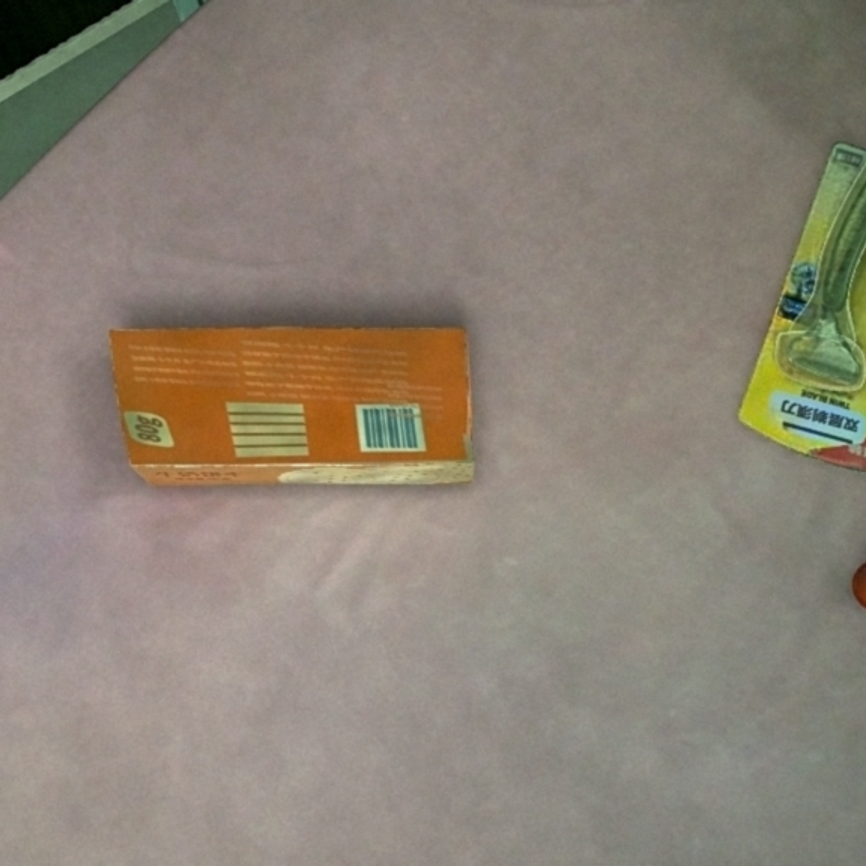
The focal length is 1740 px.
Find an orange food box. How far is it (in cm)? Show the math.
Position in the image: (355, 394)
Edge pixels: (118, 406), (471, 404)
Size in the image = √((471 - 118)² + (406 - 404)²) = 353 px
Real size ≈ 21.0 cm
Depth = focal length × real size / size in the image = 1740 × 21.0 / 353 = 103.5 cm
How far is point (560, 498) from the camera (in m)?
1.05
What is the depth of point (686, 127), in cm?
108.6
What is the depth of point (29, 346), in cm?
112.1
